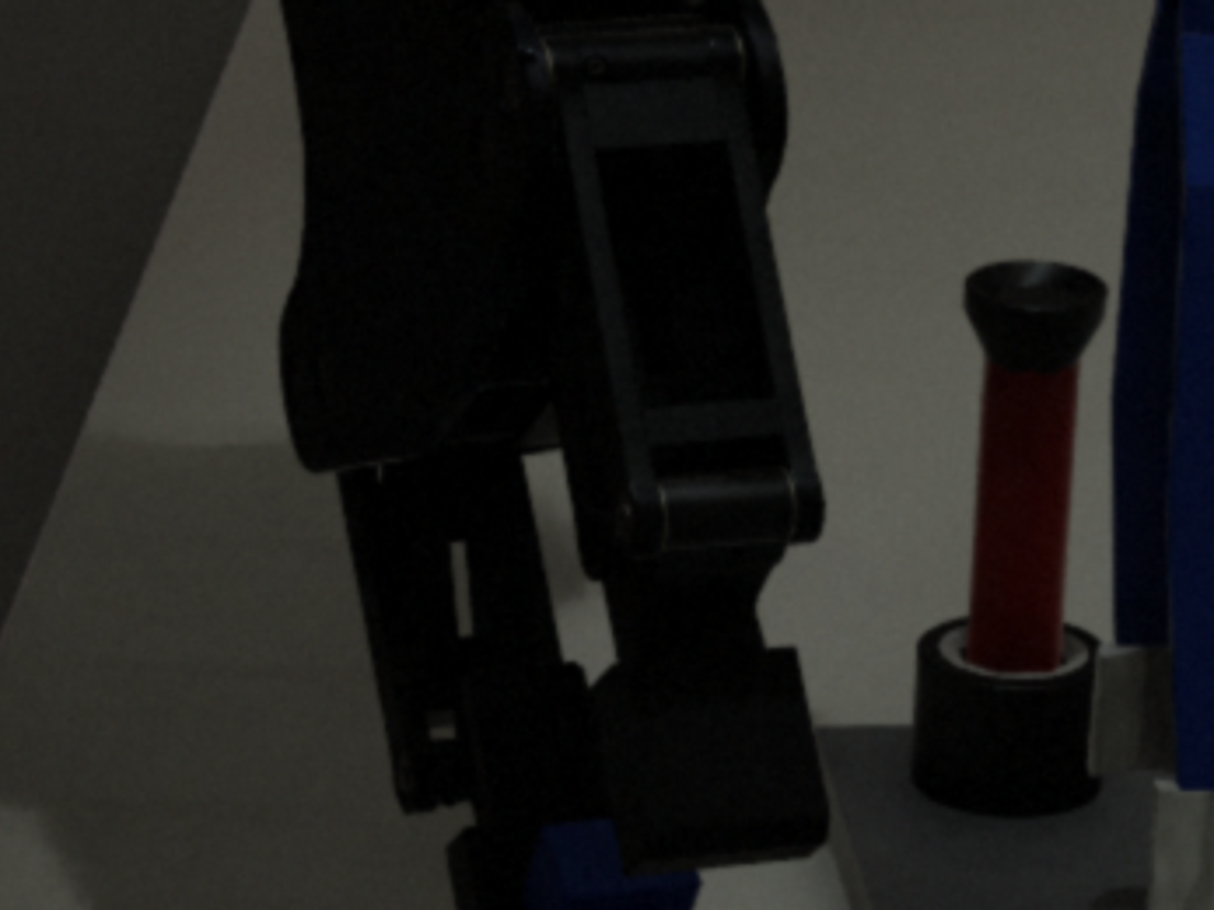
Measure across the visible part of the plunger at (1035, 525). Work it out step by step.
Physical size ≈ 4.6 cm
Edge pixels: (1035, 263), (1035, 671)
Size in pixels = 671 − 263 = 408 px
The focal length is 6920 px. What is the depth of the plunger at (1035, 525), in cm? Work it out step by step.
Depth = focal length × physical size ÷ size in pixels = 6920 × 4.6 ÷ 408 = 78.0 cm
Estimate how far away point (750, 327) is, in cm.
63.3
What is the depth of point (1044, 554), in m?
0.78
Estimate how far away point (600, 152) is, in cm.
63.1
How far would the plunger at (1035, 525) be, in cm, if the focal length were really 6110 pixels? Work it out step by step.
Depth = focal length × physical size ÷ size in pixels = 6110 × 4.6 ÷ 408 = 68.9 cm
